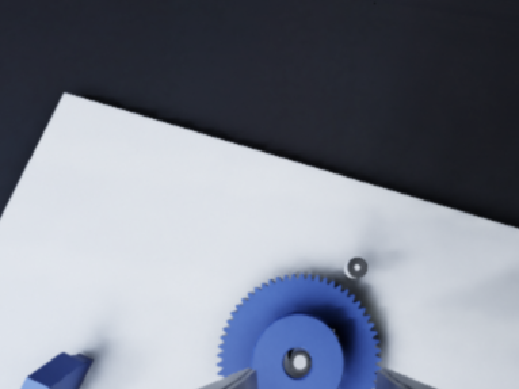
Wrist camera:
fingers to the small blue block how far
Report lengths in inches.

approx. 3.9 inches

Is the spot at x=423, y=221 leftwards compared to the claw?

no

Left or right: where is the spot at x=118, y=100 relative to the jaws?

left

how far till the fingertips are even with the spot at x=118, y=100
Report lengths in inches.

approx. 4.7 inches

